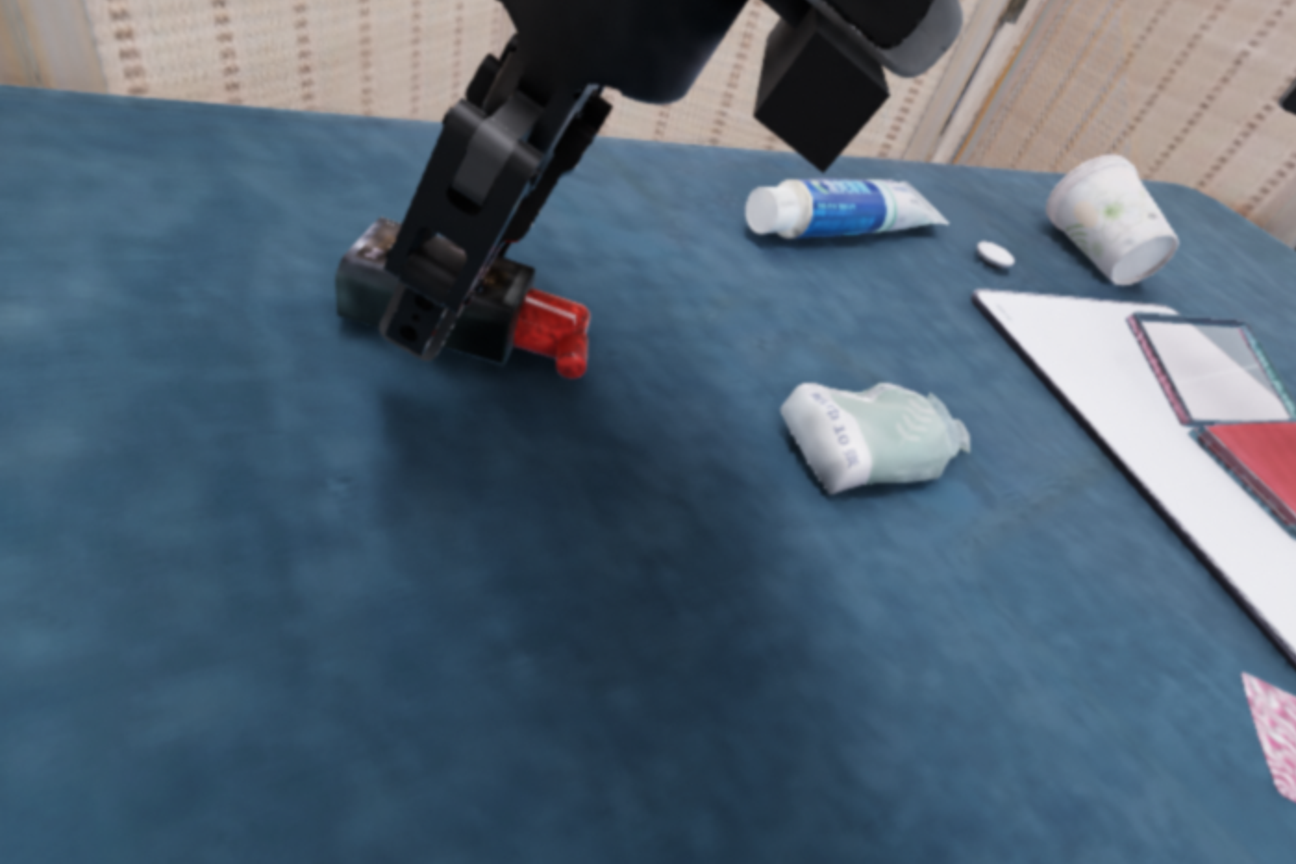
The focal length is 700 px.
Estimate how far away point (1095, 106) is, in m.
1.028
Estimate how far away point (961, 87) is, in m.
0.762
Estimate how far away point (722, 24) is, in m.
0.202
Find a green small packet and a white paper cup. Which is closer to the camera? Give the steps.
Green small packet: pixel (852, 452), depth ≈ 29.5 cm
White paper cup: pixel (1115, 245), depth ≈ 56.0 cm
Comparison: 29.5 < 56.0
Closer: green small packet
